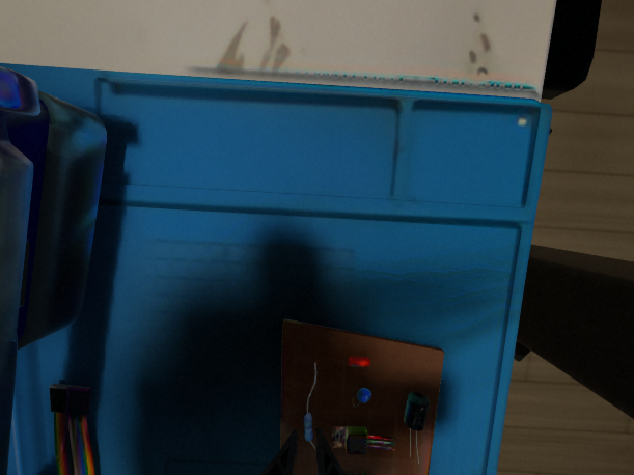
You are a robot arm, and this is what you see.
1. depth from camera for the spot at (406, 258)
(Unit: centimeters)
~11.3 cm
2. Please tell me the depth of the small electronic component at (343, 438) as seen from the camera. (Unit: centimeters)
~11.7 cm
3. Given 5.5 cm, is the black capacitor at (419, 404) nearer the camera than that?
no
